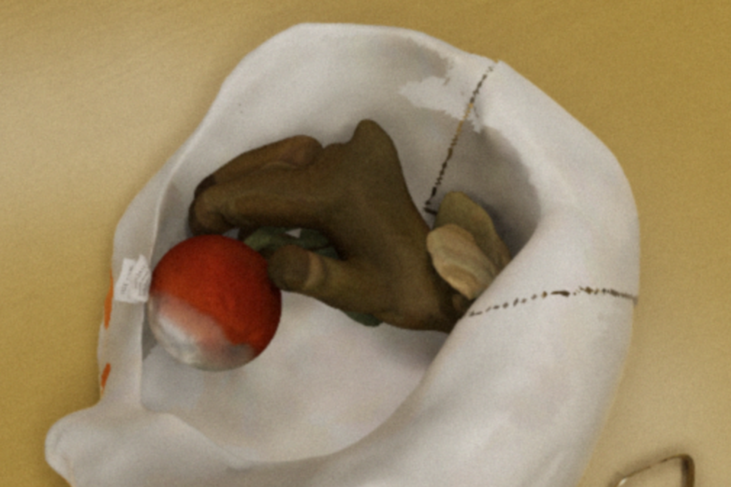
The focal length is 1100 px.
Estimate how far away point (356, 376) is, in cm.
68.1
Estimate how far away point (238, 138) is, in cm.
66.1
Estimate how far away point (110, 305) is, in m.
0.69
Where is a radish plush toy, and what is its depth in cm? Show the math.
Pixel: (225, 321)
Endpoints: (216, 235), (235, 367)
Span in the image = sqrt((235 - 216)^2 + (367 - 235)^2) = 133 px
Physical span: about 7.7 cm
Distance from the camera = focal length * physical span / span in the image = 1100 * 7.7 / 133 = 63.7 cm
